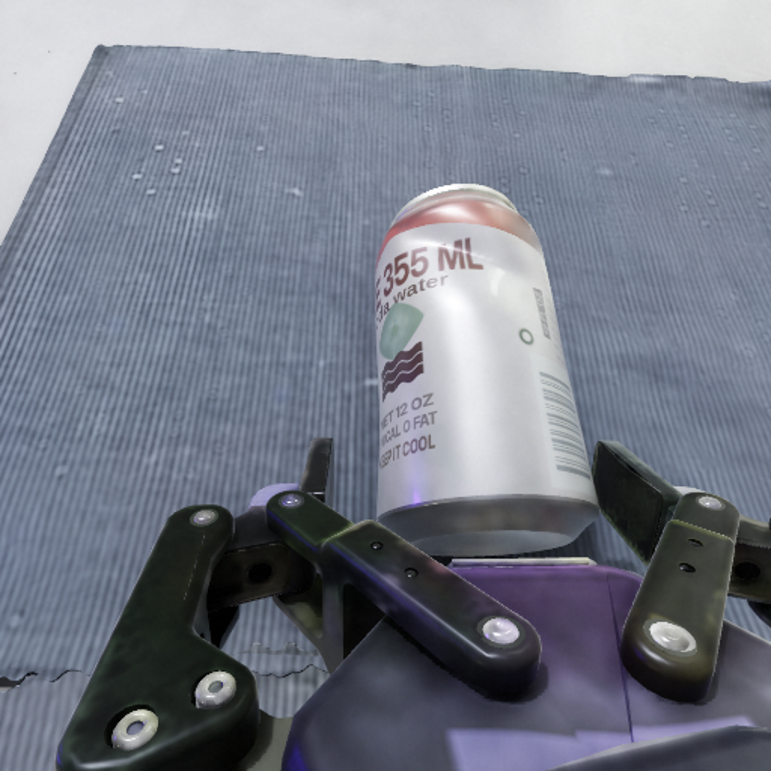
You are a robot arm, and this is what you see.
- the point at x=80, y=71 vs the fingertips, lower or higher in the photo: higher
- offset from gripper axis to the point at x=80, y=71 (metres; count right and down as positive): [-0.200, -0.165]
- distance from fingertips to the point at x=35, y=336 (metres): 0.180
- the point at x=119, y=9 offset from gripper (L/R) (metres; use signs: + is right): -0.192
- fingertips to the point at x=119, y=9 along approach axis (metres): 0.224
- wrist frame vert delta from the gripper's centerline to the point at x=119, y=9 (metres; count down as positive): -0.213
